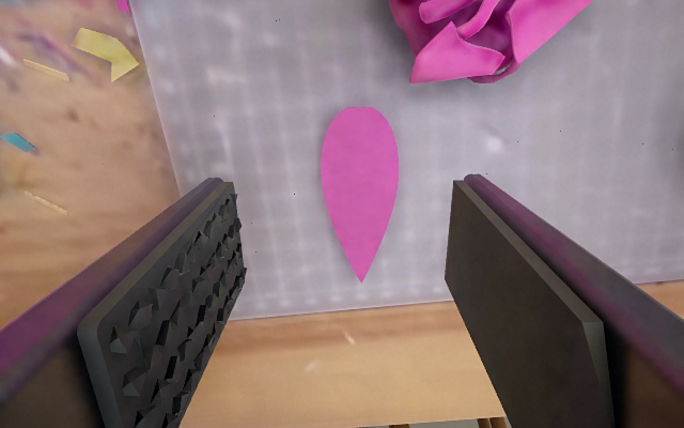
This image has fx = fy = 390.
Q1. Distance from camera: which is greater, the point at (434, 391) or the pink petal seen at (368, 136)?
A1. The point at (434, 391)

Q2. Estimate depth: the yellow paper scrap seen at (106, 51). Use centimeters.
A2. 12.1 cm

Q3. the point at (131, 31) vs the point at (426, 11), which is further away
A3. The point at (131, 31)

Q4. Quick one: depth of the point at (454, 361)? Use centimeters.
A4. 16.6 cm

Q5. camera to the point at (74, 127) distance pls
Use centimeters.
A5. 13.2 cm

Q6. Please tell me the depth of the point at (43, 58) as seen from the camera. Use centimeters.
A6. 12.4 cm

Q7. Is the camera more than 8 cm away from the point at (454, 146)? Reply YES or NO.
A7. YES

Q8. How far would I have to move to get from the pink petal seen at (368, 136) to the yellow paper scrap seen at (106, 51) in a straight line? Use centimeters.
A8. 8.6 cm

